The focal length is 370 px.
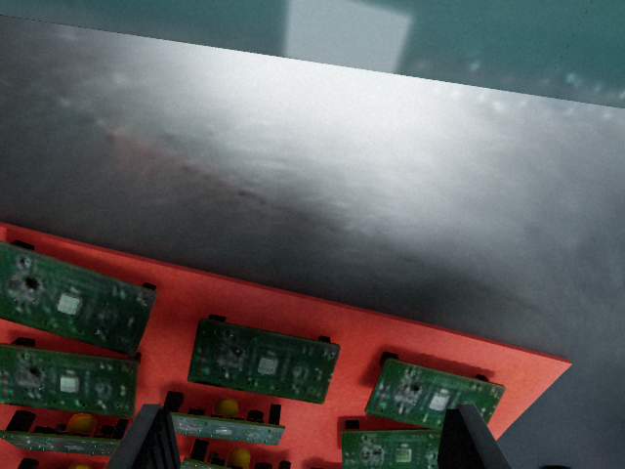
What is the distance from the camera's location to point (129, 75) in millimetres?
111

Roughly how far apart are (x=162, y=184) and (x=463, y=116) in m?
0.102

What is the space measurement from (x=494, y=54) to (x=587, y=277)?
9.8 cm

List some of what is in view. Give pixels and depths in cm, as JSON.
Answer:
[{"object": "green circuit board", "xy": [25, 272], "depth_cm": 12.9}]

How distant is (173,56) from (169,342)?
11.5 cm

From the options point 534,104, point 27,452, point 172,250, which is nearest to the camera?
point 534,104

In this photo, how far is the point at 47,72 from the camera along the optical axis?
0.111m

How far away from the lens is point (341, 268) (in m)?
0.147

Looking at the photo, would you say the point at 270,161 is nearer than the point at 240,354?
Yes

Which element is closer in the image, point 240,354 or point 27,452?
point 240,354

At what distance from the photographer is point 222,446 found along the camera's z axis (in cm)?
20.2

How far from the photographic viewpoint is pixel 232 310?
153mm

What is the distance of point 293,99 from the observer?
11.5 cm

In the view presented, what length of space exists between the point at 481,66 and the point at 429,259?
69mm

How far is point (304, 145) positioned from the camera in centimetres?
12.2

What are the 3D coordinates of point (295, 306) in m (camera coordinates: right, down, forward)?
(-0.007, 0.029, 0.152)

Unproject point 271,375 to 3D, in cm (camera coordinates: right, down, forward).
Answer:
(-1.6, 5.7, 15.1)

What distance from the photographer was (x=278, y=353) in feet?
0.487
